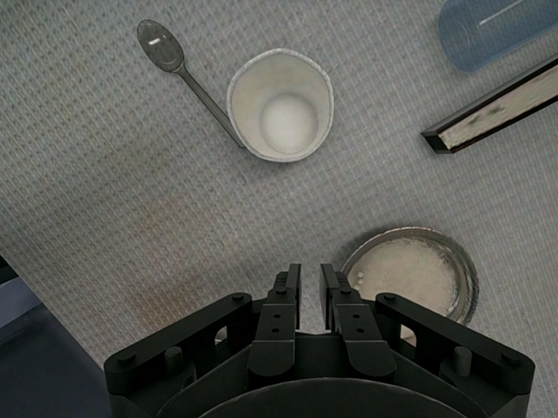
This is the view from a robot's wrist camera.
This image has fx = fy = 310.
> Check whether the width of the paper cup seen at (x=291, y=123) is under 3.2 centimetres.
No
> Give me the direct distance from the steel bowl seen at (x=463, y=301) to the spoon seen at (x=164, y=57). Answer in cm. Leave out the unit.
35.9
